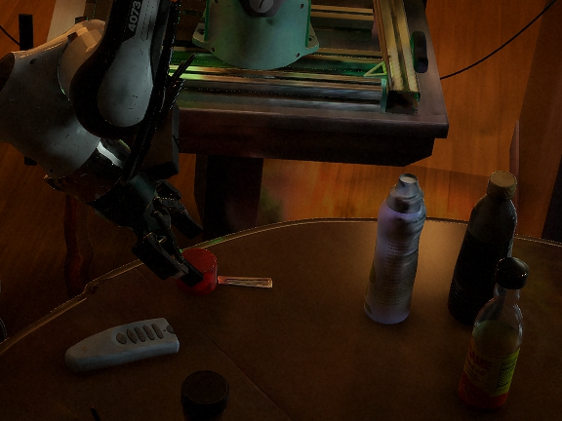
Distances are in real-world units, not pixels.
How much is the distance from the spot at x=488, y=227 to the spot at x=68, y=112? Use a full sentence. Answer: The distance separating the spot at x=488, y=227 and the spot at x=68, y=112 is roughly 0.50 m.
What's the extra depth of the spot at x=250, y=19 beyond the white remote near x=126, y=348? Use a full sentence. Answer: The depth of the spot at x=250, y=19 exceeds that of the white remote near x=126, y=348 by 0.38 m.
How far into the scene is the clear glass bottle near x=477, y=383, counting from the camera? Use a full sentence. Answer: The clear glass bottle near x=477, y=383 has a depth from the camera of 1.49 m.
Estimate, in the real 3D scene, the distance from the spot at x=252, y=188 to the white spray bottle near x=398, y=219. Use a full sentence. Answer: Going straight from the spot at x=252, y=188 to the white spray bottle near x=398, y=219 covers 0.57 m.
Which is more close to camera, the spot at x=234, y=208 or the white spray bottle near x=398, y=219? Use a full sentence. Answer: From the camera's viewpoint, the closer of the spot at x=234, y=208 and the white spray bottle near x=398, y=219 is the white spray bottle near x=398, y=219.
